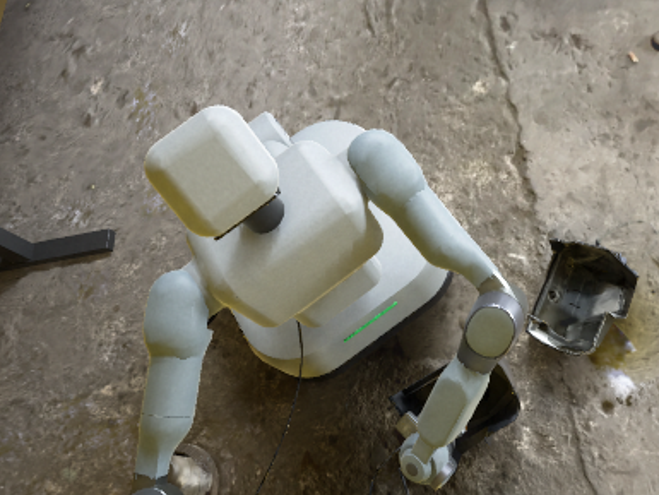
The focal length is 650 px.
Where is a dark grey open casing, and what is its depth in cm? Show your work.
Location: (599, 264)
Endpoints: (566, 352), (597, 246)
Span in pixels = √((597 − 566)² + (352 − 246)²) = 110 px
Real span ≈ 27.7 cm
Distance from the camera = focal length × real span ÷ span in pixels = 650 × 27.7 ÷ 110 = 163.7 cm
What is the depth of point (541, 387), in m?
1.609
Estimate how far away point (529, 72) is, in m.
2.027
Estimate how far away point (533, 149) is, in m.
1.905
